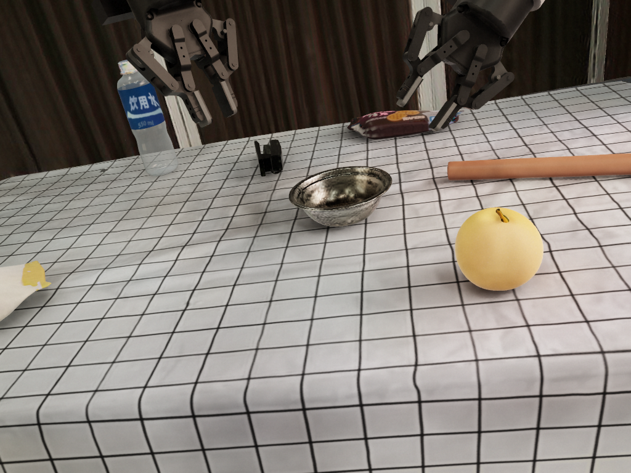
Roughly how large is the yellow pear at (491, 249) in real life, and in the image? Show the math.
Physical size ≈ 7.7 cm
Edges: (454, 249), (543, 249)
Apparent size = 543 - 454 = 89 px
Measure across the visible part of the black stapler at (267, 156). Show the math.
Physical size ≈ 4.2 cm
Edges: (257, 159), (282, 154)
Apparent size = √((282 - 257)² + (159 - 154)²) = 25 px
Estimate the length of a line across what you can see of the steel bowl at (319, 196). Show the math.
Physical size ≈ 11.8 cm
Edges: (299, 207), (391, 184)
Apparent size = √((391 - 299)² + (207 - 184)²) = 95 px
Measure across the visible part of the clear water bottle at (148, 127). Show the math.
Physical size ≈ 18.1 cm
Edges: (130, 73), (165, 174)
Apparent size = √((165 - 130)² + (174 - 73)²) = 107 px
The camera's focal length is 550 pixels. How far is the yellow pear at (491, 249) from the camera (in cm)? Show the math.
Depth = focal length × physical size / apparent size = 550 × 7.7 / 89 = 47.6 cm
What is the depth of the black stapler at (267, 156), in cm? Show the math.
Depth = focal length × physical size / apparent size = 550 × 4.2 / 25 = 92.4 cm
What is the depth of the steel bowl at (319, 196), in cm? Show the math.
Depth = focal length × physical size / apparent size = 550 × 11.8 / 95 = 68.3 cm
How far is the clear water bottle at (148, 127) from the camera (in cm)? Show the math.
Depth = focal length × physical size / apparent size = 550 × 18.1 / 107 = 93.0 cm
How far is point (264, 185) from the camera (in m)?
0.872
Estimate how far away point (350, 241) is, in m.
0.658
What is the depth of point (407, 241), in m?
0.632
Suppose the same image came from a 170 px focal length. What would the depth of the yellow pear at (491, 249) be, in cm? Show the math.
Depth = focal length × physical size / apparent size = 170 × 7.7 / 89 = 14.7 cm
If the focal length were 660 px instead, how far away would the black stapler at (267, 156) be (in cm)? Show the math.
Depth = focal length × physical size / apparent size = 660 × 4.2 / 25 = 110.9 cm
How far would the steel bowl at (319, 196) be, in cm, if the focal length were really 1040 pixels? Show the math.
Depth = focal length × physical size / apparent size = 1040 × 11.8 / 95 = 129.2 cm
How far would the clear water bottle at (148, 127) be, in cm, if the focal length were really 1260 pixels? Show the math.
Depth = focal length × physical size / apparent size = 1260 × 18.1 / 107 = 213.1 cm
